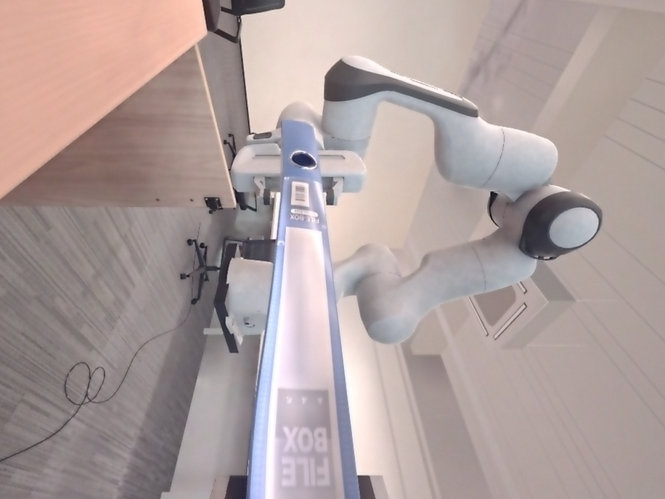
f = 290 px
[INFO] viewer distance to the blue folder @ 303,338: 13.0 cm.
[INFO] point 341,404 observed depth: 11.5 cm.
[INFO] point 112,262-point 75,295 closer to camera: Point 75,295.
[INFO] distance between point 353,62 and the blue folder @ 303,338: 47.7 cm.
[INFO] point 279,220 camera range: 18.1 cm.
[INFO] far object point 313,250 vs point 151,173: Point 151,173.
